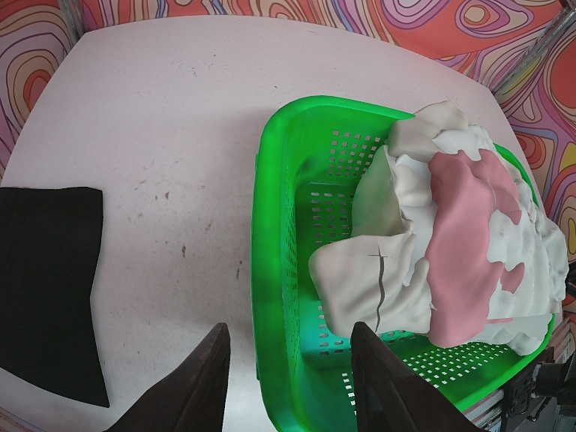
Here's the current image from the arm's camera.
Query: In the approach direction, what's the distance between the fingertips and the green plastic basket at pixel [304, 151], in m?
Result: 0.16 m
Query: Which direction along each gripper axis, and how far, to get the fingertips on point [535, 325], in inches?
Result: 10 in right, 3 in down and 1 in forward
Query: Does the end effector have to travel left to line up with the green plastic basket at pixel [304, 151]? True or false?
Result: false
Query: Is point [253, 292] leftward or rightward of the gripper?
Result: left
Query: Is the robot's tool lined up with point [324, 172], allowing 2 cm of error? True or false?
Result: false
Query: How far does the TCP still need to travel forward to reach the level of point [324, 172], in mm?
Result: 185 mm
